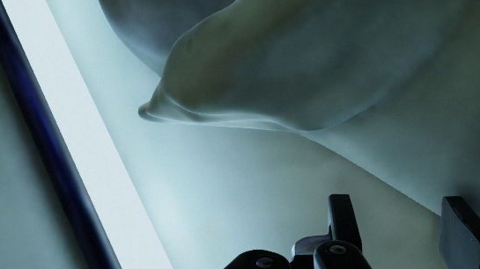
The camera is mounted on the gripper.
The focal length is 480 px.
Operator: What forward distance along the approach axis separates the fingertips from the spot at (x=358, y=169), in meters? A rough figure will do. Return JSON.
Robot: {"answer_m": 0.04}
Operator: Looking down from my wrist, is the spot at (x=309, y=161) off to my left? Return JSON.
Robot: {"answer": true}
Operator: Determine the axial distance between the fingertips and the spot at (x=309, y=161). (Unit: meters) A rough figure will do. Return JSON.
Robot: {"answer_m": 0.05}
